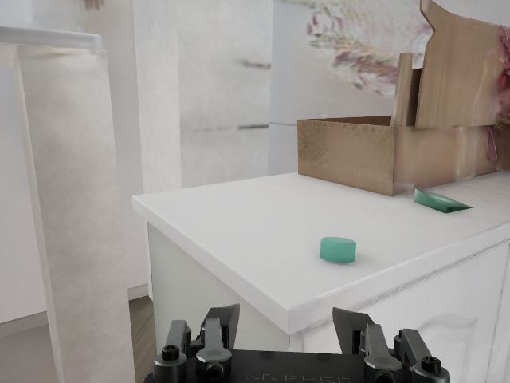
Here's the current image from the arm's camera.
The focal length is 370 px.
1. Vertically, in the tool's frame, how far is it from the tool tip's line to the green packet located at (428, 196) in m?
Up by 0.070 metres
2. How should I move, left or right, to get my gripper in line with the green packet located at (428, 196)?
Right
3. From the jaws, how far left or right is the point at (157, 256) in m?
Left by 0.200 metres
4. Distance of the point at (293, 339) from the gripper fingertips in m?
0.117 metres
